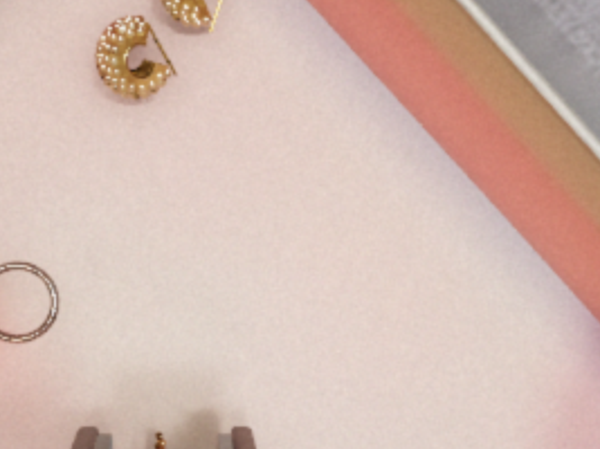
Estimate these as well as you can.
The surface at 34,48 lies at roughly 15.4 cm from the camera.
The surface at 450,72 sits 13.7 cm from the camera.
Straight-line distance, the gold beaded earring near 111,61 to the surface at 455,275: 9.6 cm.
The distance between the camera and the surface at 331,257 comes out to 16.2 cm.
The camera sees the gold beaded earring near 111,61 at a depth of 14.2 cm.
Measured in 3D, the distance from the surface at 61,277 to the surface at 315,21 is 8.7 cm.
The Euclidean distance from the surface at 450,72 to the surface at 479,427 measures 8.6 cm.
